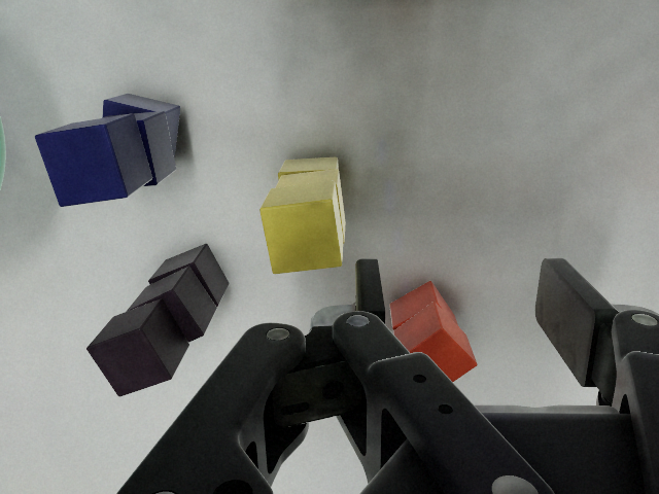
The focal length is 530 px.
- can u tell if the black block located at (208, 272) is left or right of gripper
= left
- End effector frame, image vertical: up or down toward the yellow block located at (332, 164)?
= up
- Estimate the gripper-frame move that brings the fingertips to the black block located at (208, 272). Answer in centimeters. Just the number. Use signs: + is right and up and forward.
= [-10.2, -3.5, +8.0]
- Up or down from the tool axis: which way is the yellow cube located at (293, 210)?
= up
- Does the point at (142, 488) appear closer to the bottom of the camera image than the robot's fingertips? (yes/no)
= Yes.
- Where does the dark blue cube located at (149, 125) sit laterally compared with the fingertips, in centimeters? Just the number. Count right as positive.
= -11.2
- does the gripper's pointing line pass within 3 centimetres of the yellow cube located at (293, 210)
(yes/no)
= No.
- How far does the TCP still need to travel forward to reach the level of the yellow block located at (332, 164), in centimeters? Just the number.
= 8.0
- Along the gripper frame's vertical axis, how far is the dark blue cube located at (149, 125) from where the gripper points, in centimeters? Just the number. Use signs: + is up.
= +4.2
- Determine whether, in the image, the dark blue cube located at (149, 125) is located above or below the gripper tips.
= Above.
